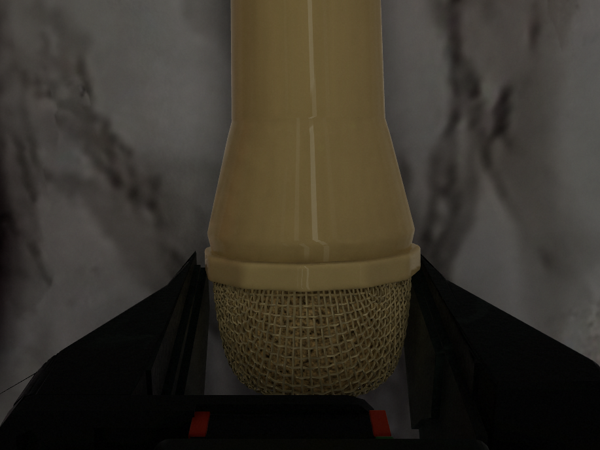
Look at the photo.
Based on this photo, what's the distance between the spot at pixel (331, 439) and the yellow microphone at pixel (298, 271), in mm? 49 millimetres
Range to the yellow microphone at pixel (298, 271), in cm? 15.3 centimetres
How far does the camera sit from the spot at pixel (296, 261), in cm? 15.5 centimetres
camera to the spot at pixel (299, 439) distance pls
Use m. 0.110 metres
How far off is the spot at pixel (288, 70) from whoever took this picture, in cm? 15.7 centimetres
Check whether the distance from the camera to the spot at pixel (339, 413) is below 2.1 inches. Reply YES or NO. NO
